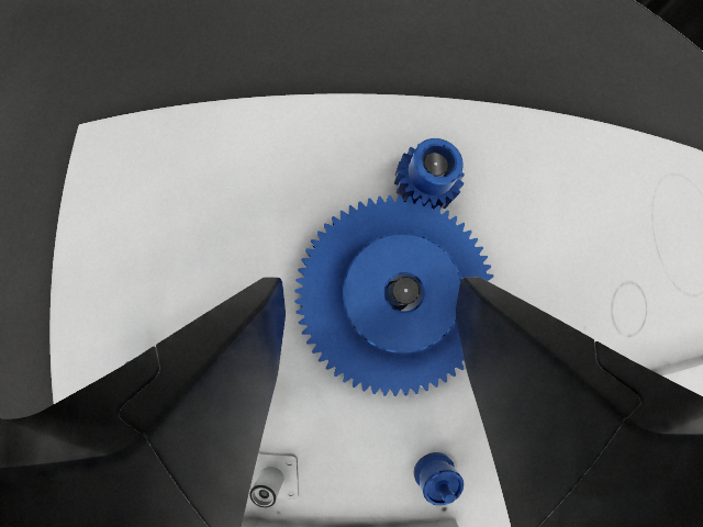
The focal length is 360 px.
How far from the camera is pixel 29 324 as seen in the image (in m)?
0.120

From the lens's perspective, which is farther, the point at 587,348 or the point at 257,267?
the point at 257,267

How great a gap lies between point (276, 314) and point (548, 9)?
0.212 m

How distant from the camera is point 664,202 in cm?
12.4

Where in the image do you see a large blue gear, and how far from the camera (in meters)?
(354, 310), 0.097 meters

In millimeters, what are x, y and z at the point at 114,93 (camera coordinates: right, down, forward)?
(-115, -83, 136)

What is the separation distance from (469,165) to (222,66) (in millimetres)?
114

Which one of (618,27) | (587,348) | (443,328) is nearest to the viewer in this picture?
(587,348)

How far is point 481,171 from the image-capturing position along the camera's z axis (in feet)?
0.407

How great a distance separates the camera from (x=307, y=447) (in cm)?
11.0

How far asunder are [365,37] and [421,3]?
0.128 feet

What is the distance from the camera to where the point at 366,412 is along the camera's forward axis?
112 millimetres

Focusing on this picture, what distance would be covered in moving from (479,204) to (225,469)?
0.370ft

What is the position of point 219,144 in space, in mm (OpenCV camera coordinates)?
(-50, -45, 125)

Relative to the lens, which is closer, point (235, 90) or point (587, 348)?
point (587, 348)

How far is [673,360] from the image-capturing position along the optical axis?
114 millimetres

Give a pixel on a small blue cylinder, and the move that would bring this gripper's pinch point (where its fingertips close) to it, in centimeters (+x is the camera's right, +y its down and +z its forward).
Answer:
[434, 470], offset (2.1, 5.6, 1.7)

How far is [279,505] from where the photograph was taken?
107 millimetres

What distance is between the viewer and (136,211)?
12.1 centimetres
